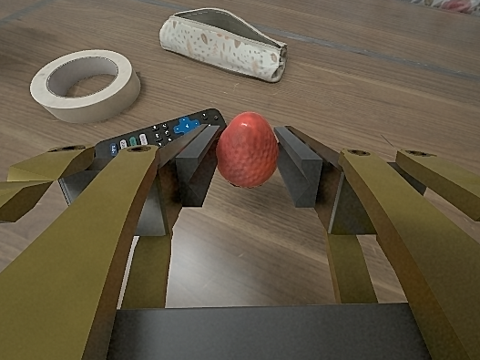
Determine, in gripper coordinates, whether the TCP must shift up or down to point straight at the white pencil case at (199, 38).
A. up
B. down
A.
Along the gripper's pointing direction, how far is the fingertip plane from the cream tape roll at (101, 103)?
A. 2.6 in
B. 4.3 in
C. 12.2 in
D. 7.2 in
B.
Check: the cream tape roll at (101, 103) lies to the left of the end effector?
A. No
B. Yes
B.
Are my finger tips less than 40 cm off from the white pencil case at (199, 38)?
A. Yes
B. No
A.
